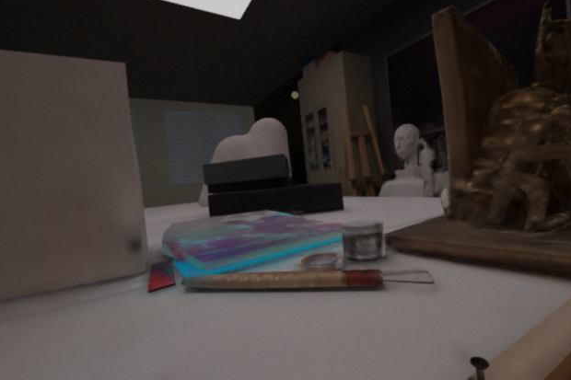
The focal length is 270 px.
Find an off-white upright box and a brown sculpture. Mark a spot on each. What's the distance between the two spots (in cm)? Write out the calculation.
Off-white upright box: pixel (49, 233), depth: about 36.6 cm
Brown sculpture: pixel (542, 200), depth: about 30.9 cm
Difference in the image plane: about 62.4 cm
Depth difference = 36.6 - 30.9 = 5.7 cm
Total distance = sqrt(difference in the image plane^2 + depth difference^2) = sqrt(62.4^2 + 5.7^2) = 62.7 cm
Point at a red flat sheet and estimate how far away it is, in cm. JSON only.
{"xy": [166, 274], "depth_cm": 38.1}
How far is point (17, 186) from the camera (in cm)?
35.4
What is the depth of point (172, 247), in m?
0.47
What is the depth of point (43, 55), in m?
0.39
